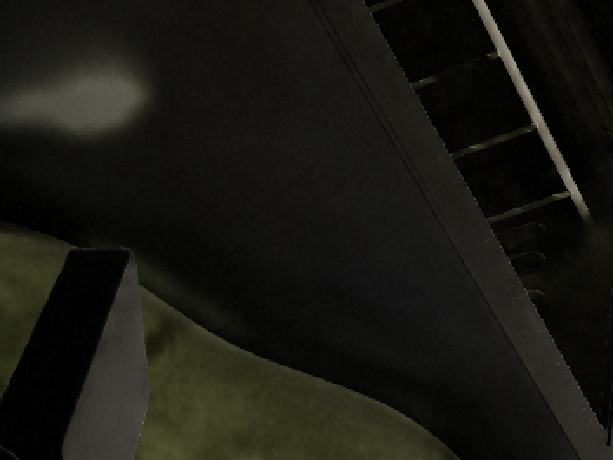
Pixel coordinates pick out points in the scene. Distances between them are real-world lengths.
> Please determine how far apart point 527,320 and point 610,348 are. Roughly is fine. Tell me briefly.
Approximately 3 inches.
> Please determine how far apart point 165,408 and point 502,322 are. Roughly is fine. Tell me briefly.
Approximately 3 inches.
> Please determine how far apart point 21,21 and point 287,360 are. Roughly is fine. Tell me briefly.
Approximately 4 inches.
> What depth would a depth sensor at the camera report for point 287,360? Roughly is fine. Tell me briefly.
Looks like 13 inches.
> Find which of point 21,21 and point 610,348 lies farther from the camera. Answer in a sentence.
Point 610,348 is more distant.
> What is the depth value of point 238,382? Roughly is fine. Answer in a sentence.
It's about 12 inches away.
